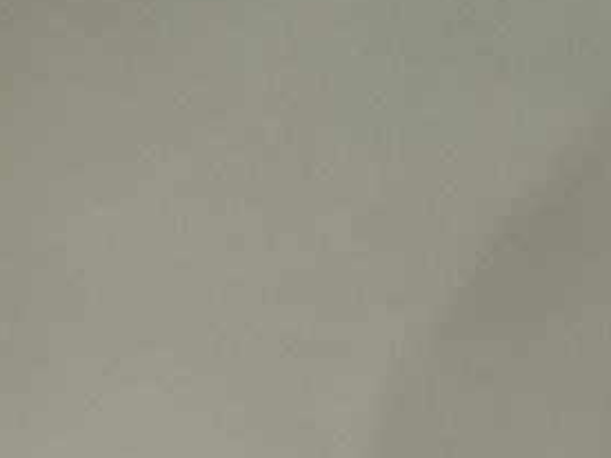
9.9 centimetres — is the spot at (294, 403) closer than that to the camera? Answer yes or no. no
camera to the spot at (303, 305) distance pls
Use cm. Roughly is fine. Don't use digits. twenty-four centimetres
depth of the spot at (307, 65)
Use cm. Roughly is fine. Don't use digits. twenty-four centimetres
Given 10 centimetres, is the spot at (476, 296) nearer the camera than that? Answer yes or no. no
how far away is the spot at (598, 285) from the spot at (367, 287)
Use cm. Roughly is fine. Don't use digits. five centimetres
